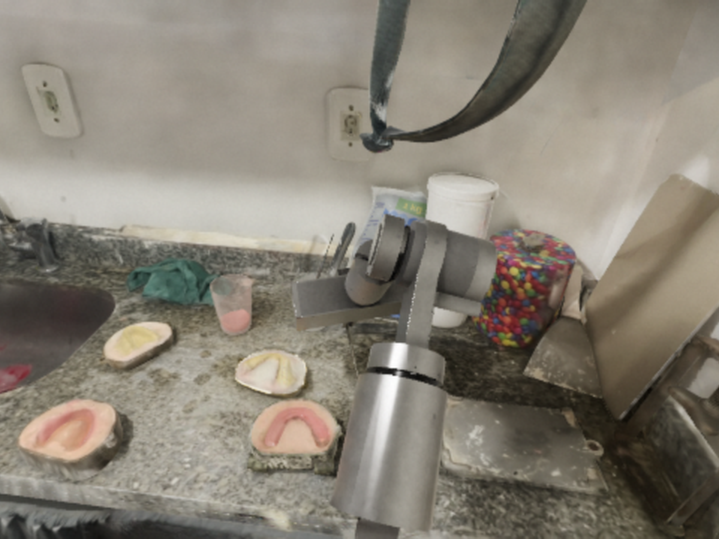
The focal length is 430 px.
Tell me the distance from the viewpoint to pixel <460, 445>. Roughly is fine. Approx. 57 cm.
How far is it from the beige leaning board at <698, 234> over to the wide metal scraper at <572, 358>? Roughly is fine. Approx. 27 cm.
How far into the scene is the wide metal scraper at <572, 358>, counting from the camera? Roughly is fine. Approx. 71 cm.
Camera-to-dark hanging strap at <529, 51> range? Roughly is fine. Approx. 31 cm.
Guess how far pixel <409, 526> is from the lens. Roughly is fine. Approx. 27 cm.
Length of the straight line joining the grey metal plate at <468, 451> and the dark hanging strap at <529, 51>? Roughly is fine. Approx. 48 cm.
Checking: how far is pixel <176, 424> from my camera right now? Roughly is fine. Approx. 60 cm.
